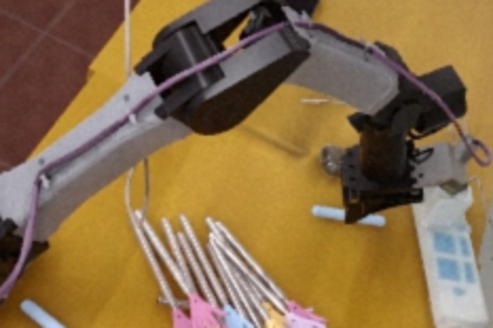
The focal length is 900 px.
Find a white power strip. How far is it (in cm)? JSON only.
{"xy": [449, 299], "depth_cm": 118.2}
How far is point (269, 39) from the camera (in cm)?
78.8
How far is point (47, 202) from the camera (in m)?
0.837
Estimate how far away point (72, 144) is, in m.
0.829
